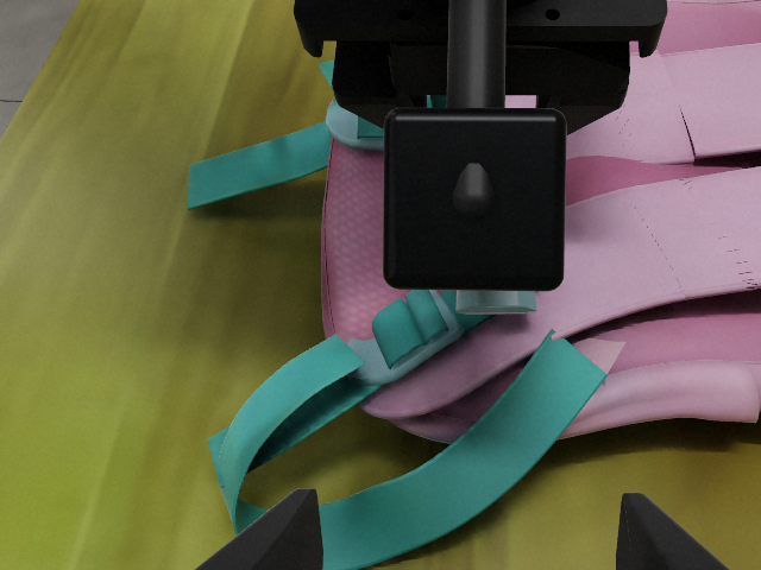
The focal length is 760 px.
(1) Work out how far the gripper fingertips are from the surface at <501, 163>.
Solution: About 9 centimeters
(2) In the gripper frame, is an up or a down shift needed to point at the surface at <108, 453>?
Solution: Down
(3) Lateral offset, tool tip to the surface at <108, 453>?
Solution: 14 centimeters left
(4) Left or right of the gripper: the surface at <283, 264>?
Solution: Left
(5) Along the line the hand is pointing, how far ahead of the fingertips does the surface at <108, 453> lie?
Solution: About 15 centimeters
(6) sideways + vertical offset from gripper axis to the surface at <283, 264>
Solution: 9 centimeters left / 6 centimeters down
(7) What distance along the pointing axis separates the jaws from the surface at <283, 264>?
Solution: About 23 centimeters
